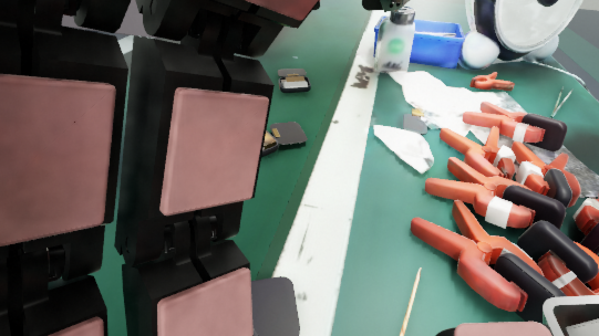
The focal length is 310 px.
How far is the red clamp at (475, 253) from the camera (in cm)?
22.1
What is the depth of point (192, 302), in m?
0.074
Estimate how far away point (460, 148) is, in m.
0.321
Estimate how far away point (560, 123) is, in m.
0.310
